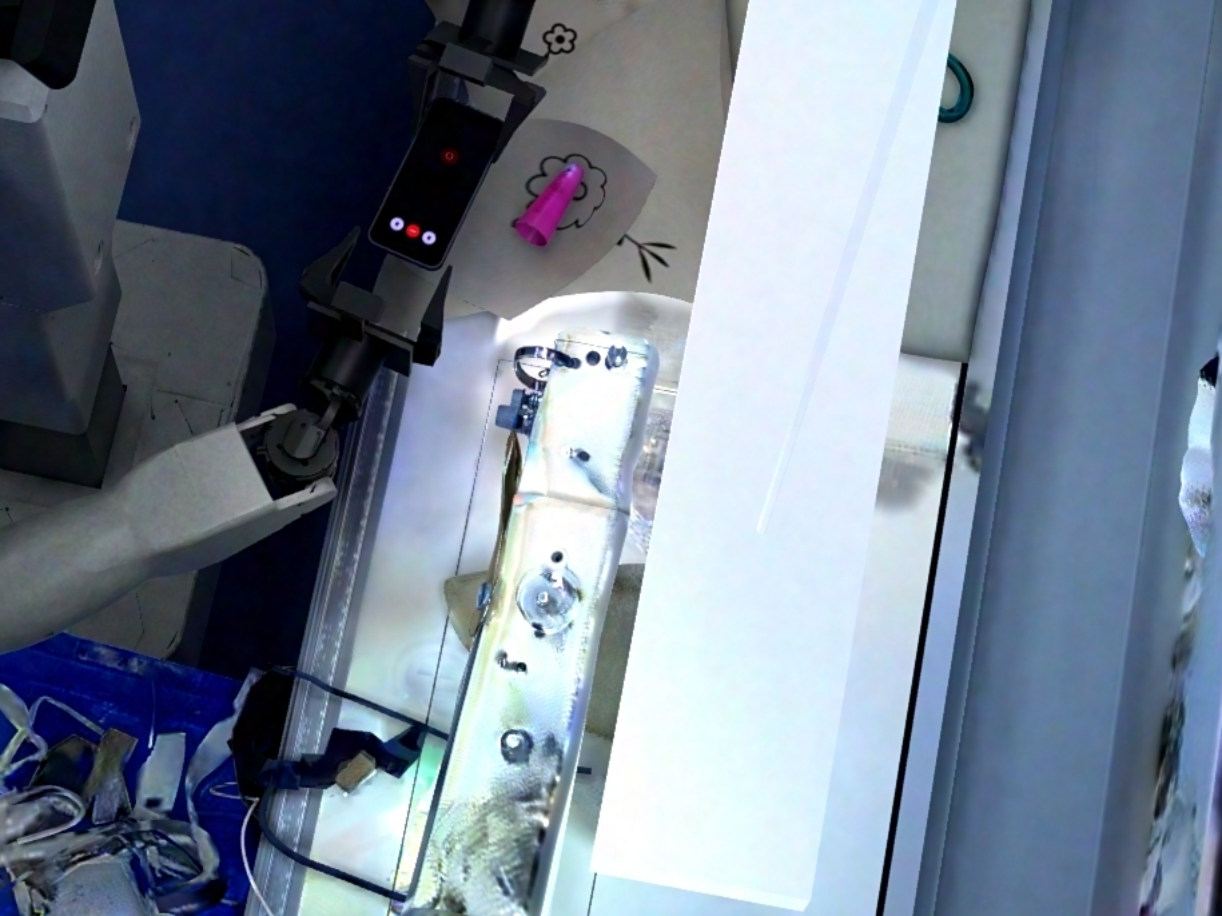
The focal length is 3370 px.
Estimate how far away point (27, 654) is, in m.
3.35
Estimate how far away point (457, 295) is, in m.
3.23
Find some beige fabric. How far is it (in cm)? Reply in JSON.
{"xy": [672, 64], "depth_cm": 330.8}
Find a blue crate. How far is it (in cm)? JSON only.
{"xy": [124, 700], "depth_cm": 333.7}
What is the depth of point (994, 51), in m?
3.29
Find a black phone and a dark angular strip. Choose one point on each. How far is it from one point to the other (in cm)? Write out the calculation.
Black phone: at (432, 203), depth ≈ 307.2 cm
Dark angular strip: at (358, 759), depth ≈ 308.4 cm
Offset in the image plane ≈ 51.3 cm
Depth offset = 308.4 - 307.2 = 1.2 cm
Distance = √(offset in the image plane² + depth offset²) = √(51.3² + 1.2²) = 51.3 cm
